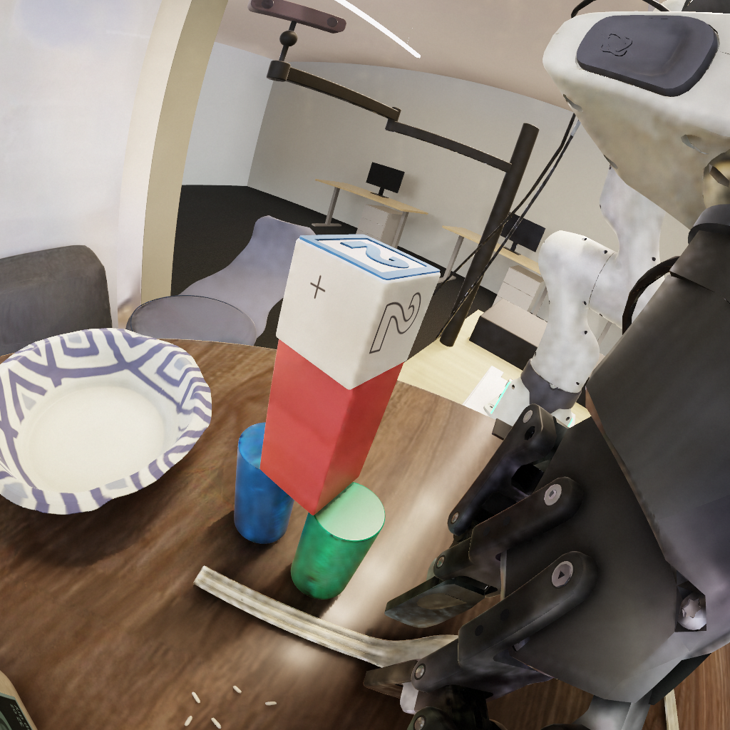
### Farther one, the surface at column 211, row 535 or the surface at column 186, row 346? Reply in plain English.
The surface at column 186, row 346 is further away.

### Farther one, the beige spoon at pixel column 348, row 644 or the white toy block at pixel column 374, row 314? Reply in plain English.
The beige spoon is further away.

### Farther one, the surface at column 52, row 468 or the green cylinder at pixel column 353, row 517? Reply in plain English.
The surface at column 52, row 468 is further away.

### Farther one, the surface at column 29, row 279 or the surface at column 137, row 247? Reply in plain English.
The surface at column 137, row 247 is further away.

